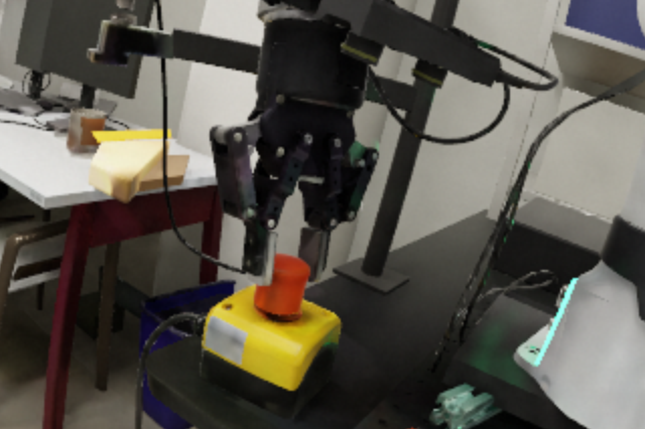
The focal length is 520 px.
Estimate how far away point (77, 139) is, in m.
1.288
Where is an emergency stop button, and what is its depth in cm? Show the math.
Position in the image: (291, 276)
Endpoints: (273, 313), (289, 256)
Size in pixels = √((289 − 273)² + (313 − 256)²) = 59 px
True size ≈ 4.1 cm
Depth = focal length × true size ÷ size in pixels = 520 × 4.1 ÷ 59 = 36.1 cm
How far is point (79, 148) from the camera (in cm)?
129.6
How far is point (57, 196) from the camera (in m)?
1.025
